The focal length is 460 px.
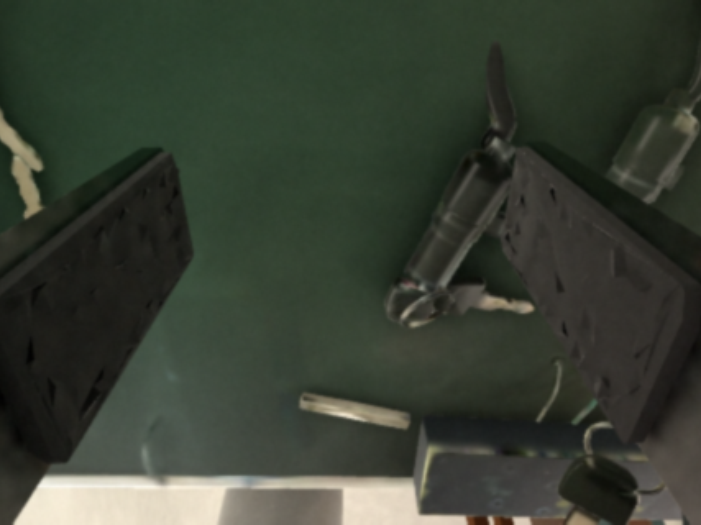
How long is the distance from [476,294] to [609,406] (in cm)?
14.1

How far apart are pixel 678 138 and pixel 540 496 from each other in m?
0.186

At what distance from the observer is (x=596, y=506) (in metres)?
0.148

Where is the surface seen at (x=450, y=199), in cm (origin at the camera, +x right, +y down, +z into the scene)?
(3.7, -2.3, 16.9)

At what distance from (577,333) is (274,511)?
0.554m

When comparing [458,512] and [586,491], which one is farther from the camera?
[458,512]

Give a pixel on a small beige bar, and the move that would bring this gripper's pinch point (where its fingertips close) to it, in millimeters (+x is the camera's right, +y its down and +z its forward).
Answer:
(375, 415), offset (13, 90, 142)

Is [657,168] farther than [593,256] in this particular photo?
Yes

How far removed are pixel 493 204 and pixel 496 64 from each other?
1.91 inches

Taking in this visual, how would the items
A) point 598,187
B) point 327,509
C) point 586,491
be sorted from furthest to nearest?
point 327,509, point 586,491, point 598,187

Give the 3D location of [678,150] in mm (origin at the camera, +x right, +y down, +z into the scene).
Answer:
(113, -39, 156)

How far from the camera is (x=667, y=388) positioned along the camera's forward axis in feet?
0.159

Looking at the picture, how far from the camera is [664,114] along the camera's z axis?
0.154 m

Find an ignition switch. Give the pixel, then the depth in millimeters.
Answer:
(488, 189), 162 millimeters

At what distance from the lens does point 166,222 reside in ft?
0.278

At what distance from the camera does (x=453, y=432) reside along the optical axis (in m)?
0.234

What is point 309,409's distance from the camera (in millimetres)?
233

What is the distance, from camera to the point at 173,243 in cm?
8.6

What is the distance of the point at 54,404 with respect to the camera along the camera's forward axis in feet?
0.171
